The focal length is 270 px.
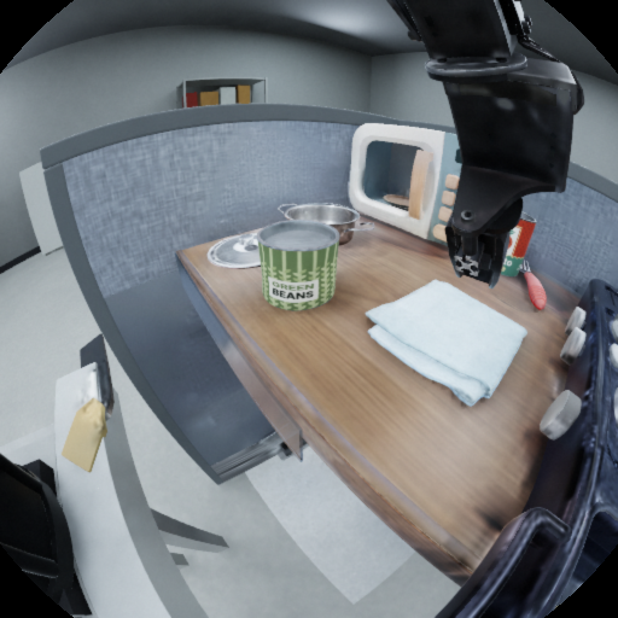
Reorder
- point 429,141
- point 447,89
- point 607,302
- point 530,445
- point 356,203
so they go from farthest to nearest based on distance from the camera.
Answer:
point 356,203
point 429,141
point 607,302
point 530,445
point 447,89

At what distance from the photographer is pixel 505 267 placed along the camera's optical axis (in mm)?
263

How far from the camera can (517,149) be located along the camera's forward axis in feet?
0.207

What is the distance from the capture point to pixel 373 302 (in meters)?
0.219

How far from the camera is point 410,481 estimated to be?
10.3 centimetres

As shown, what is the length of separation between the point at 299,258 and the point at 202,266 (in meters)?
0.139

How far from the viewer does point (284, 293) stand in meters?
0.202

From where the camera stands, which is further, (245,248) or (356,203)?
(356,203)

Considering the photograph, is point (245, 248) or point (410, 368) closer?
point (410, 368)

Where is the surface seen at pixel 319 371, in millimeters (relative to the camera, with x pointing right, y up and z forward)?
(6, -38, 161)

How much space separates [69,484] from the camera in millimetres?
79

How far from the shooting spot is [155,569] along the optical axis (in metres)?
0.065

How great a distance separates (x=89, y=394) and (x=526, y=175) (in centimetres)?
26.0

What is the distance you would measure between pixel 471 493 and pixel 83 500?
0.196m

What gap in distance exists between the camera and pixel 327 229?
8.59 inches

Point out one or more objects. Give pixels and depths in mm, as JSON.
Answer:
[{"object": "silver pot lid", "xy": [228, 254], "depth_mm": 276}, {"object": "red fork", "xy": [536, 287], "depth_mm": 219}, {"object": "blue cloth", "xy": [410, 324], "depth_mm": 186}]

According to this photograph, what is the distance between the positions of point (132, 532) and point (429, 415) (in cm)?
16.7

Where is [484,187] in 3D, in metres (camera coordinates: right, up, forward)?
(0.066, 0.045, 0.078)
